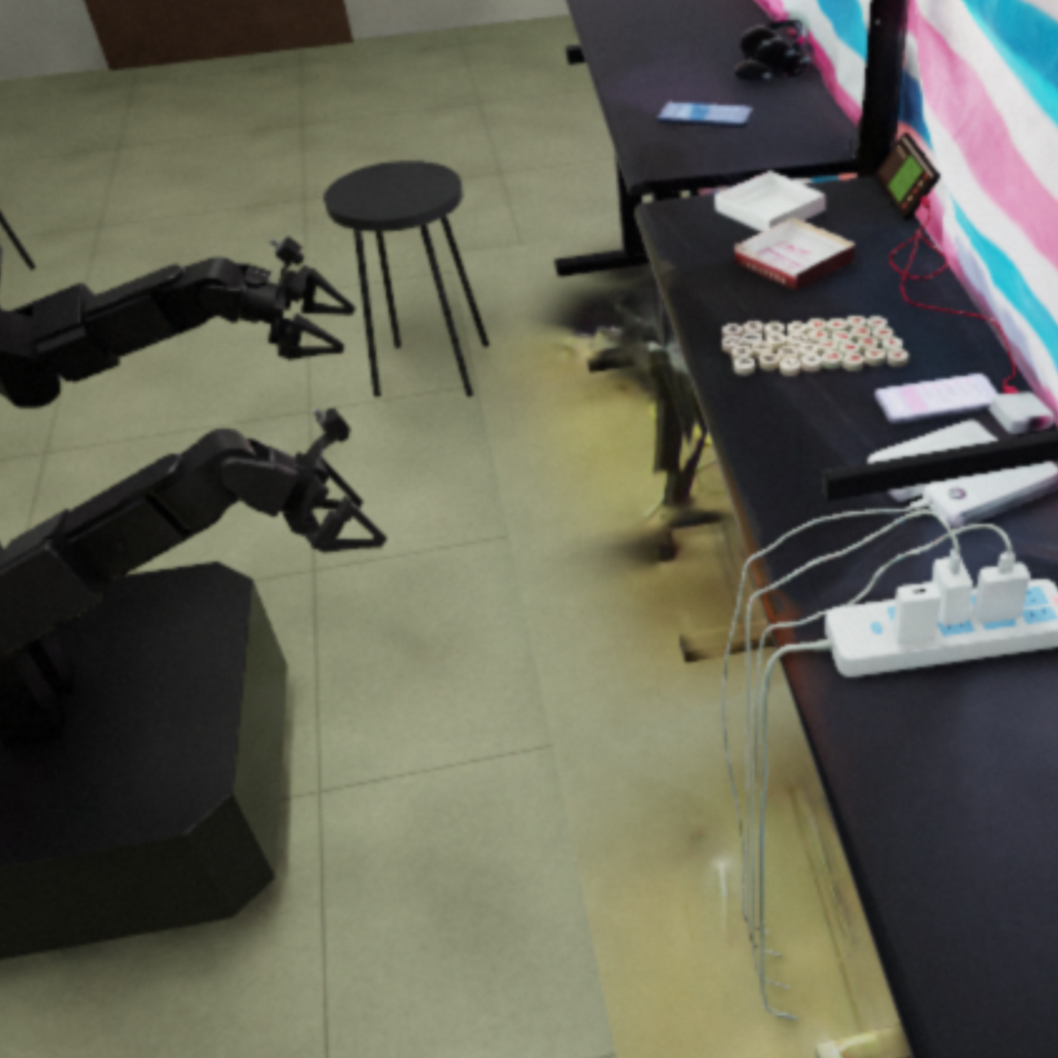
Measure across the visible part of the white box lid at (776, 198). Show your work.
True size ≈ 14.2 cm
Edges: (722, 215), (809, 188)
Size in pixels = √((809 − 722)² + (215 − 188)²) = 91 px
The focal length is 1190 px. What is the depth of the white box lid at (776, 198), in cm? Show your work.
Distance = focal length × true size ÷ size in pixels = 1190 × 14.2 ÷ 91 = 185.7 cm
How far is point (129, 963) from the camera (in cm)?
180.9
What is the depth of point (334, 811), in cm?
199.8
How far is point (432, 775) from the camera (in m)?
2.044
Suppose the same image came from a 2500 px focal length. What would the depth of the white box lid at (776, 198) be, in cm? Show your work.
Distance = focal length × true size ÷ size in pixels = 2500 × 14.2 ÷ 91 = 390.1 cm
